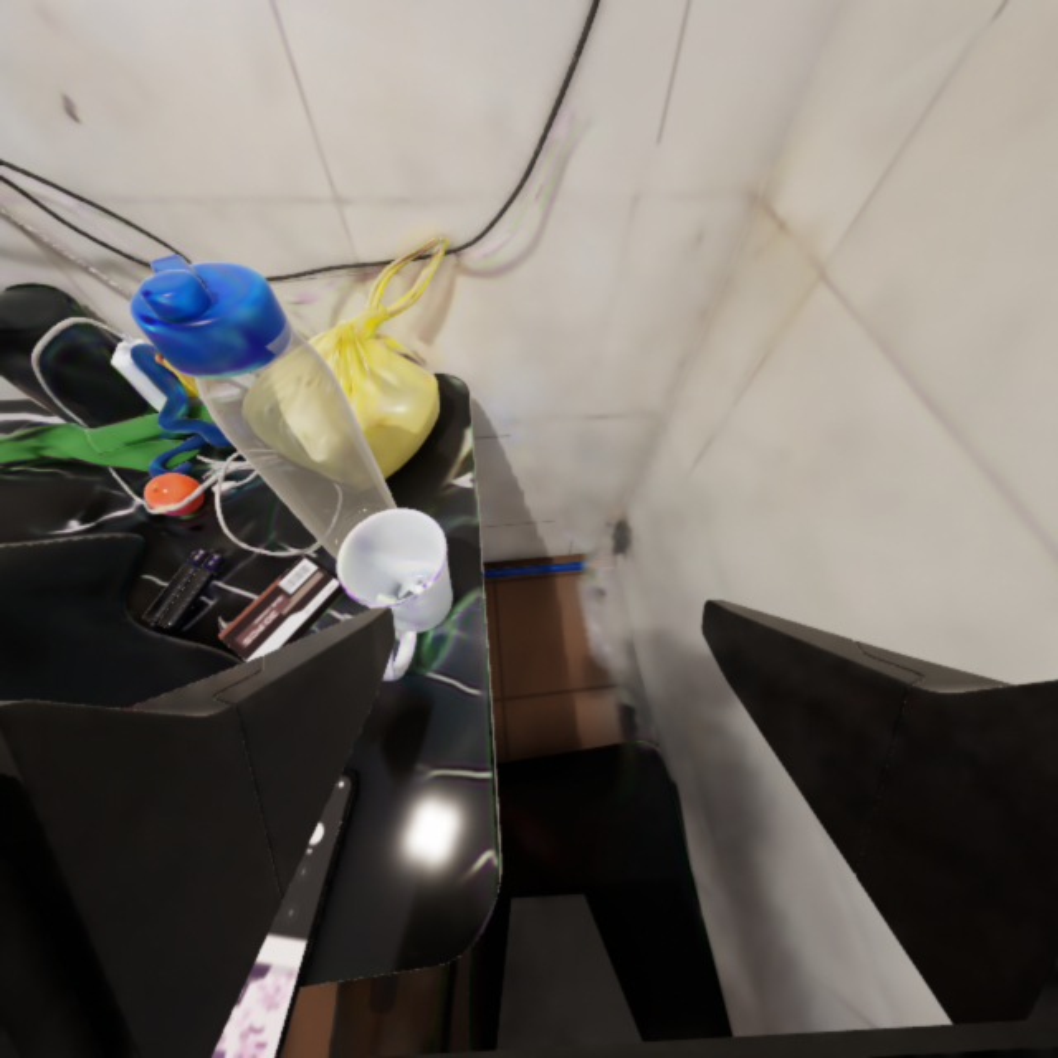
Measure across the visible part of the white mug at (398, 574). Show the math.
Real span ≈ 11.3 cm
Opposite edges: (372, 515), (424, 631)
Apparent span = √((424 − 372)² + (631 − 515)²) = 127 px
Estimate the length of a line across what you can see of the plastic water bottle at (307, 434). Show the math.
Real span ≈ 7.9 cm
Opposite edges: (257, 474), (348, 403)
Apparent span = √((348 − 257)² + (474 − 403)²) = 115 px
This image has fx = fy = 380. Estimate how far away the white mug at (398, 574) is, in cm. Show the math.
Distance = focal length × real span / apparent span = 380 × 11.3 / 127 = 33.8 cm
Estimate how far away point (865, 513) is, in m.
0.320
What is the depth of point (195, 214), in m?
0.367
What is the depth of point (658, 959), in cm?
69.3
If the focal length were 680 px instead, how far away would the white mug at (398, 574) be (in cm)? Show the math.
Distance = focal length × real span / apparent span = 680 × 11.3 / 127 = 60.5 cm
